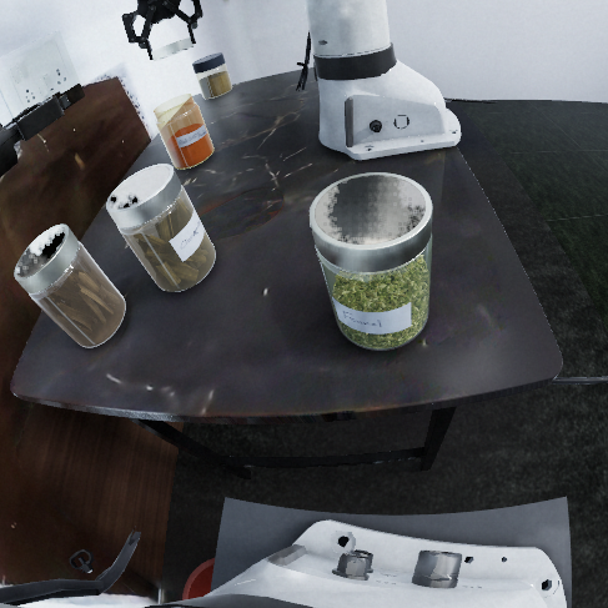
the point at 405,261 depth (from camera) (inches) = 7.8
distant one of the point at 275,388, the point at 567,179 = point at 567,179
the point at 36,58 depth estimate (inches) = 18.3
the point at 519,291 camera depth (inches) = 10.8
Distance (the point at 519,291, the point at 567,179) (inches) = 64.9
